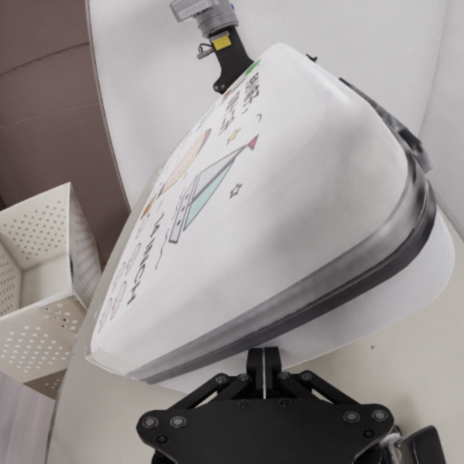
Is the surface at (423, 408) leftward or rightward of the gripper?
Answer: right
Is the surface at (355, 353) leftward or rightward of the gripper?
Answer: right
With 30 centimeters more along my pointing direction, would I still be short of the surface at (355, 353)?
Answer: No.
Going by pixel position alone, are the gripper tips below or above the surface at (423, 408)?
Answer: Above.
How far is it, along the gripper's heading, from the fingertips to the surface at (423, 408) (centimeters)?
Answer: 5.7
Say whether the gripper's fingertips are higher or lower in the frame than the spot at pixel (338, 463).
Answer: Higher.
